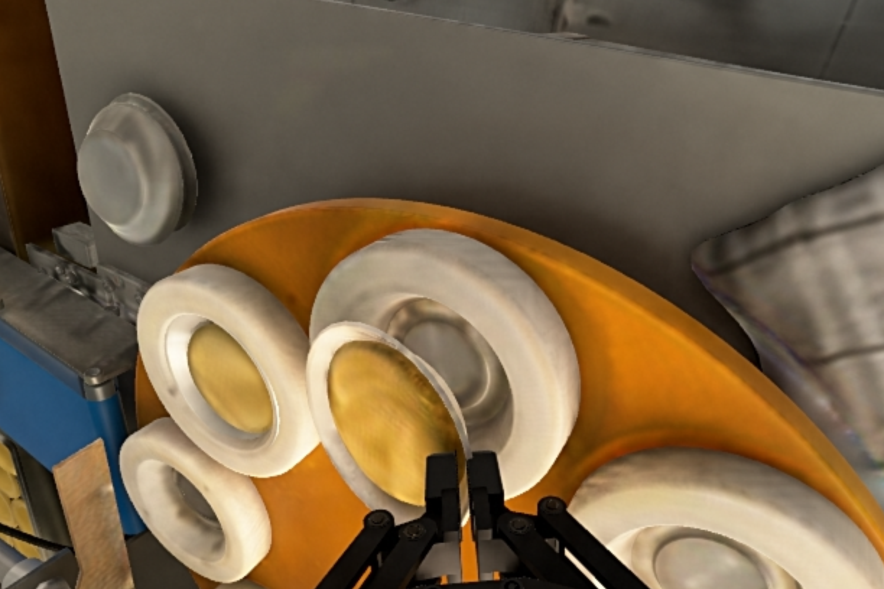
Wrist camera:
**Along the direction of approach, how far does the bent metal strip near (78, 491) lie ahead of the tips in inches?**
about 4in

**Give me the in-plane correction for aiming the gripper at the bent metal strip near (78, 491). Answer in inches.**
8in to the left / 4in down

**How far do the arm's fingertips sit from the filled mold near (223, 384) in inches?**
about 6in

